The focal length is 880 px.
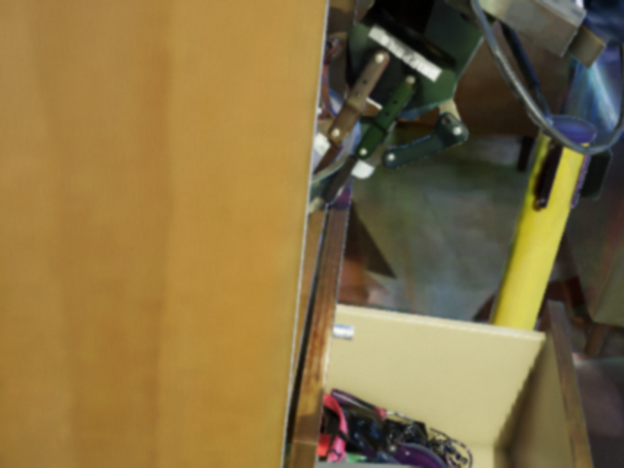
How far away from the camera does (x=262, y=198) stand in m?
0.421

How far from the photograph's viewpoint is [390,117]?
1.904 ft

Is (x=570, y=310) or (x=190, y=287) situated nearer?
(x=190, y=287)

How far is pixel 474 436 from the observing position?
94.0 cm

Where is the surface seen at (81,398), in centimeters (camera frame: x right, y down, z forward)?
(-13.5, 9.6, 51.3)

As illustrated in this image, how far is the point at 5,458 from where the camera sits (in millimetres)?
551

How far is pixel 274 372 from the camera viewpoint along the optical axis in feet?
1.587

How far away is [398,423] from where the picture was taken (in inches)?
36.58

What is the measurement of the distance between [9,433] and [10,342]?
0.076m

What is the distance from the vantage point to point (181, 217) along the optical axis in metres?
0.433

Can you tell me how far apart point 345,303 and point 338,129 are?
5.879 feet

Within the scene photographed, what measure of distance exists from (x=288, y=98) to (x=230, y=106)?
27 mm

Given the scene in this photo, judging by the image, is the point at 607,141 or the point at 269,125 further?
the point at 607,141

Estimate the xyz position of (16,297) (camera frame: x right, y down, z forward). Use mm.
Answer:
(-160, 34, 475)

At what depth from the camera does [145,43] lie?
38.4cm

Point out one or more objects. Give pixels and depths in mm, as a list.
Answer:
- coiled red collar [338, 451]: 846 mm
- purple dog collar [411, 451]: 869 mm

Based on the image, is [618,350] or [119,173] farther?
[618,350]

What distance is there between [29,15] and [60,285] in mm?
149
